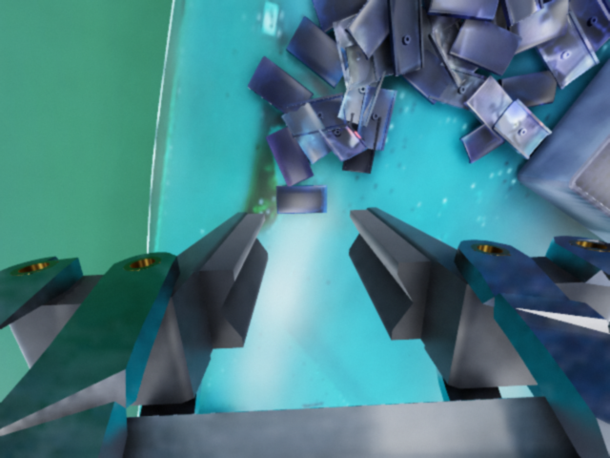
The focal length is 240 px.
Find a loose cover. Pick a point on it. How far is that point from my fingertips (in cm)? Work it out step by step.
Where the fingertips would meet: pixel (308, 234), depth ≈ 10.9 cm
Loose cover: pixel (316, 203), depth ≈ 13.2 cm
Ahead = object depth − fingertip depth = 13.2 − 10.9 = 2.3 cm
Right of the fingertips ≈ 0.5 cm
Down from the fingertips ≈ -1.6 cm
Distance = √(ahead² + right² + down²) = √(2.3² + 0.5² + (-1.6)²) = 2.8 cm
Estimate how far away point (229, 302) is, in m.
0.06
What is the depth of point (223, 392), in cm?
17.5
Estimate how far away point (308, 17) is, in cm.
10.9
